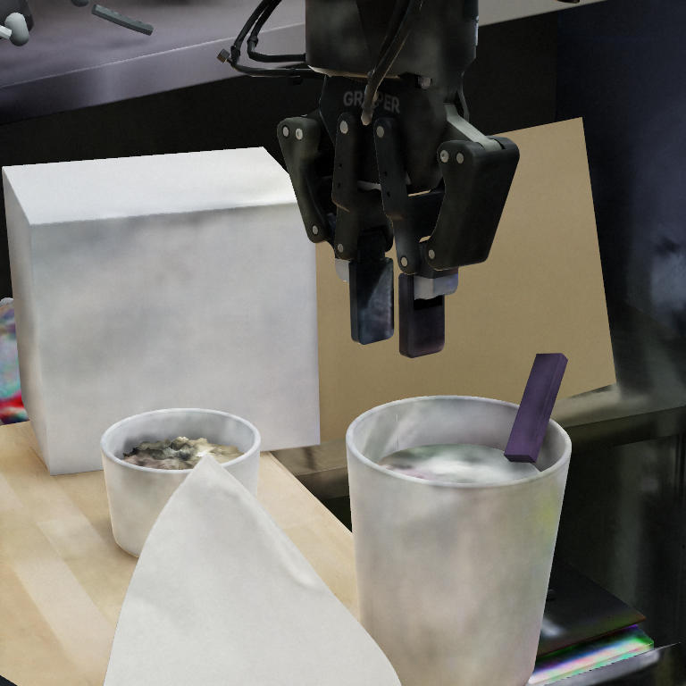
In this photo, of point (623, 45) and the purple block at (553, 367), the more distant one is point (623, 45).
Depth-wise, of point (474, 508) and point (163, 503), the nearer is point (474, 508).
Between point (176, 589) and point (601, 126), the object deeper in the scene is point (601, 126).
